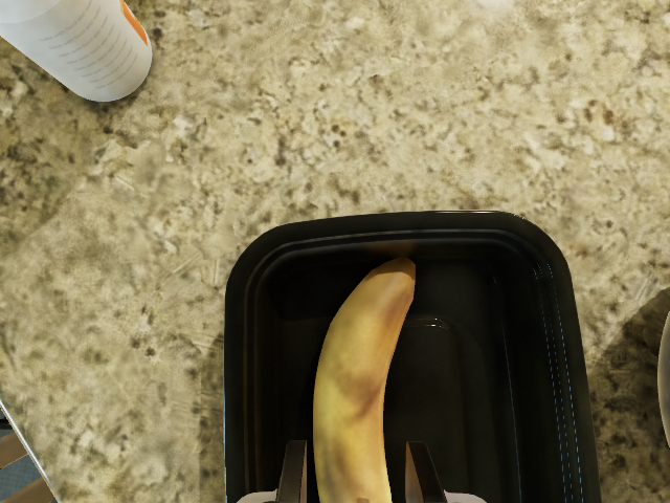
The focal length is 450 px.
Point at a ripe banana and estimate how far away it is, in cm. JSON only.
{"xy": [361, 468], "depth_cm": 19.3}
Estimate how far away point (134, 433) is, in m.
0.23
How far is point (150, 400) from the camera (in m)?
0.23
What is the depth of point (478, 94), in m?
0.24
